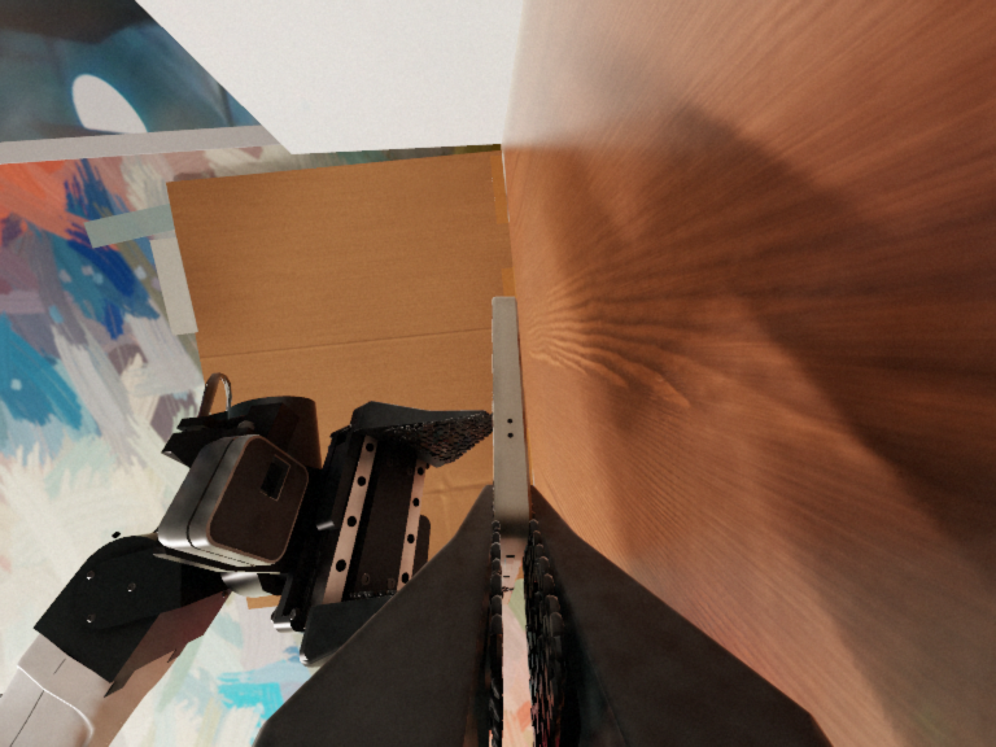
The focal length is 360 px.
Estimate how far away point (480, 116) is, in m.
0.550
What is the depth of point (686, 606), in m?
0.172
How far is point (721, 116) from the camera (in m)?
0.116
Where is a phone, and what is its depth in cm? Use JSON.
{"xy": [505, 442], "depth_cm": 8.7}
